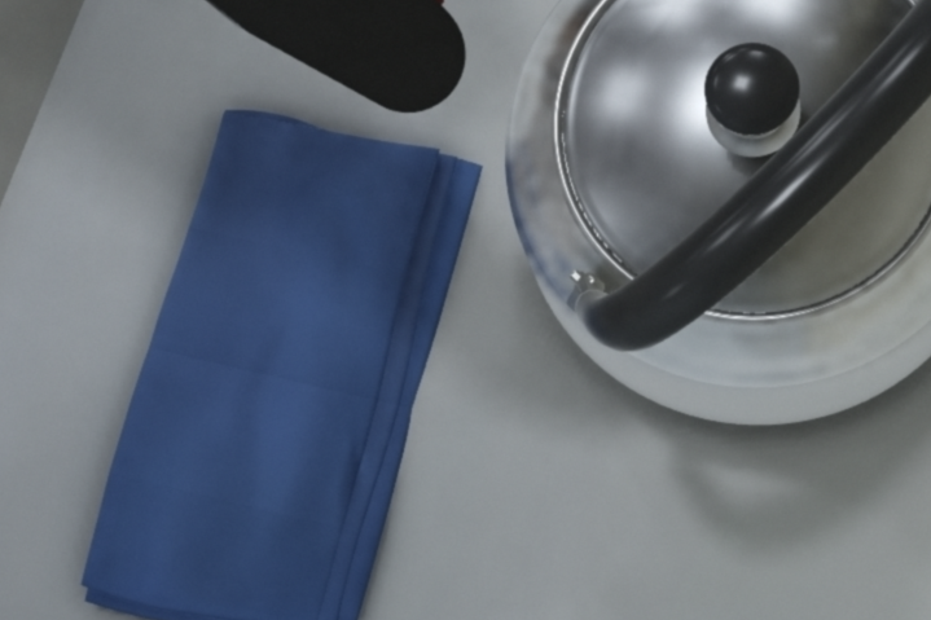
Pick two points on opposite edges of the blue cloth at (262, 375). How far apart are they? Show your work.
Actual size ≈ 9.6 cm
Endpoints: (150, 345), (410, 416)
Apparent size = √((410 - 150)² + (416 - 345)²) = 270 px
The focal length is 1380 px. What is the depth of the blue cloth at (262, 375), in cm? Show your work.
Distance from the camera = focal length × actual size / apparent size = 1380 × 9.6 / 270 = 49.1 cm
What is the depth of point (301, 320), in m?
0.48
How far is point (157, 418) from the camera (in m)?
0.48
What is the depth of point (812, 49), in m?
0.38
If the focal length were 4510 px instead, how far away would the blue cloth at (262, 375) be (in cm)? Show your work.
Distance from the camera = focal length × actual size / apparent size = 4510 × 9.6 / 270 = 160.4 cm
